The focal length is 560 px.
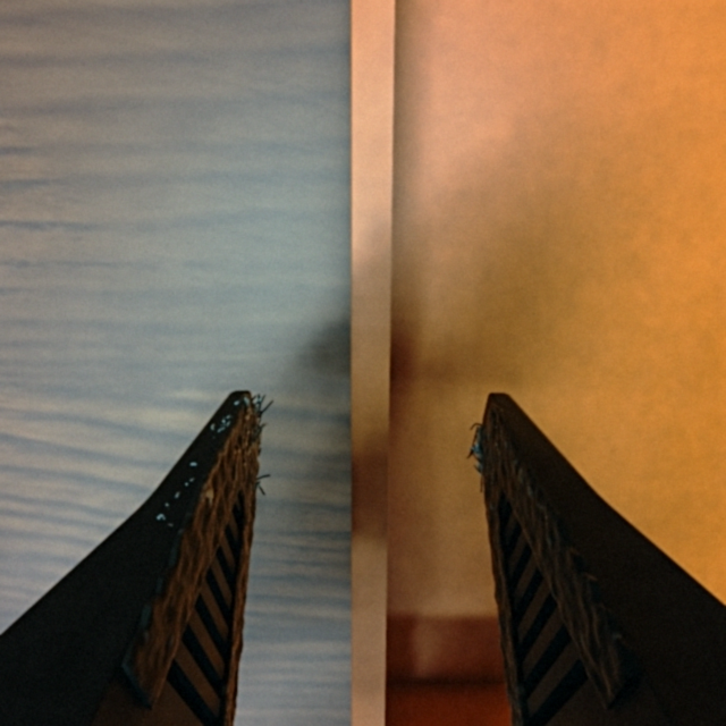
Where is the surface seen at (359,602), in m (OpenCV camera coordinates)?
(-0.001, 0.055, 0.128)

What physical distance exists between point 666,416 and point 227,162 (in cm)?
13.8

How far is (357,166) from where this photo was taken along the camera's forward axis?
0.11 metres

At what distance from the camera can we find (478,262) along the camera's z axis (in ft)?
0.48

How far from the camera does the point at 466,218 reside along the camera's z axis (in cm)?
14.5

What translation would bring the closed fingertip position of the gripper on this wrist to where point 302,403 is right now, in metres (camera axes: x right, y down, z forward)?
(-0.019, 0.001, 0.047)

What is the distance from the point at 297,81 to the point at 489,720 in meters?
0.18

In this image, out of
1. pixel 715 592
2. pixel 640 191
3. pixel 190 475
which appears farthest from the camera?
pixel 715 592

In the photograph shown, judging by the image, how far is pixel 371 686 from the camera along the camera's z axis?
13.3 cm

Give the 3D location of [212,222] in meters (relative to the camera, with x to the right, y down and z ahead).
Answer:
(-0.040, -0.037, 0.149)

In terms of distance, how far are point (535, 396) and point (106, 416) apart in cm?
12.2

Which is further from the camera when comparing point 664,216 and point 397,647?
point 397,647

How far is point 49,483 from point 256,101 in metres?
0.12

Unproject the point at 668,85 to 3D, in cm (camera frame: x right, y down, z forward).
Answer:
(7.6, -6.9, 13.9)

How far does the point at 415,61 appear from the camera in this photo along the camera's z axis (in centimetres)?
13.7

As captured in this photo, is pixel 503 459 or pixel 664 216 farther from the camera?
pixel 664 216

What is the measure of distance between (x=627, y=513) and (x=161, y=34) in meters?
0.18

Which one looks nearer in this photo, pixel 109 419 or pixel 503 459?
pixel 503 459

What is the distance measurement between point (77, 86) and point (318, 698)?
19.1cm

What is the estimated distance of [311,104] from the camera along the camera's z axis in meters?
0.14

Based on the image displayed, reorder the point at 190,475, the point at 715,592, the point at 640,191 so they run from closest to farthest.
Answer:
the point at 190,475
the point at 640,191
the point at 715,592

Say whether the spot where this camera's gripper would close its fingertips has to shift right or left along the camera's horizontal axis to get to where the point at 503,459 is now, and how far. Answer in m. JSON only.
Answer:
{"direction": "right", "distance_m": 0.022}

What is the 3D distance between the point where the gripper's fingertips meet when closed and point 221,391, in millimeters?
62

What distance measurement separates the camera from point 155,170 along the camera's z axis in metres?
0.15

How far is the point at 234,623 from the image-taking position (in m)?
0.10

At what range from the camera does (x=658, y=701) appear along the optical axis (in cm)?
5.1

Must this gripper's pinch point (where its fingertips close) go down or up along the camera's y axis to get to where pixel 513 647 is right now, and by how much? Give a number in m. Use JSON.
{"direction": "down", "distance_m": 0.037}
